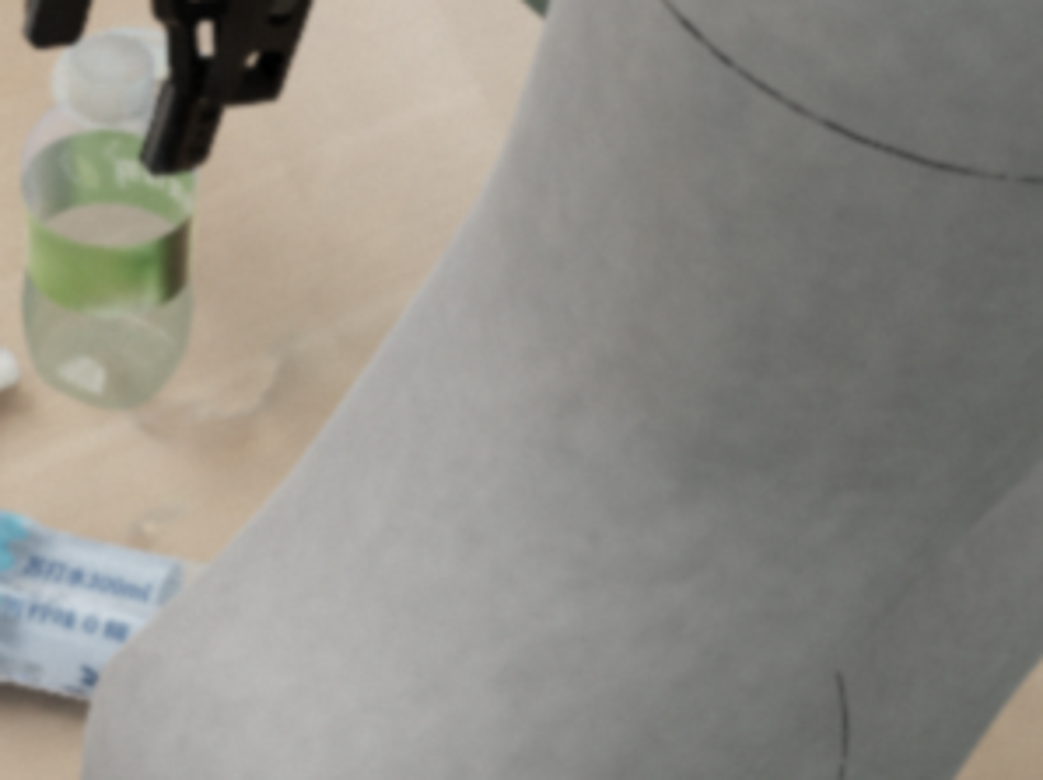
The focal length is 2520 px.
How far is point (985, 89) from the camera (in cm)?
33.7
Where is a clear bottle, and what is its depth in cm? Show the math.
Pixel: (92, 337)
Edges: (24, 253), (191, 253)
Size in the image = 191 - 24 = 167 px
True size ≈ 6.2 cm
Distance from the camera = focal length * true size / size in the image = 2520 * 6.2 / 167 = 93.6 cm
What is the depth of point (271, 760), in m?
0.436
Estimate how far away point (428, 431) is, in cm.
43.3
